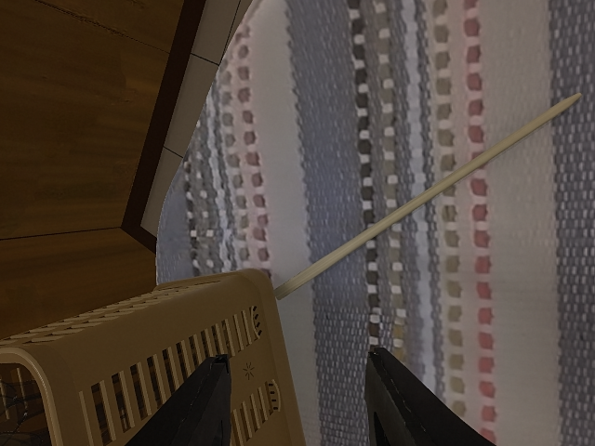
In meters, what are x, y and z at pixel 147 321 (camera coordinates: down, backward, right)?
(0.044, -0.171, -0.066)

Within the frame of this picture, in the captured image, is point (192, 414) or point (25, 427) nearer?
point (192, 414)

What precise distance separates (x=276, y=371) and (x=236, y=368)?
0.037 meters

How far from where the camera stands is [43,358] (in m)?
0.131

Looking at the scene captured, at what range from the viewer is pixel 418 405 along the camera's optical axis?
0.065m

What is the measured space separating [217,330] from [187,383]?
12.9cm

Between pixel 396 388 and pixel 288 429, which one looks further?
pixel 288 429

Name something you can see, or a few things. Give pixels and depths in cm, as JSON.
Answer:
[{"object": "chopstick", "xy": [458, 175], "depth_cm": 20.0}]

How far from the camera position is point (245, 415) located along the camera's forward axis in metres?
0.212

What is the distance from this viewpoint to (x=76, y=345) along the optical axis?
14.3cm

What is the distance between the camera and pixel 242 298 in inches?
9.02

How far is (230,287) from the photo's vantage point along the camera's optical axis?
0.748 ft

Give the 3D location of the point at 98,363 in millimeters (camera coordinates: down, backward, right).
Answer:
(52, -143, -74)

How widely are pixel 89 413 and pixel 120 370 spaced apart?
17 mm

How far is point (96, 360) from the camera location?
5.64 inches

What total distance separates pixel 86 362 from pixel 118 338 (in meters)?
0.016

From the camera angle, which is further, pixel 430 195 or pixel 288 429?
pixel 288 429

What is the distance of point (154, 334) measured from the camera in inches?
6.66
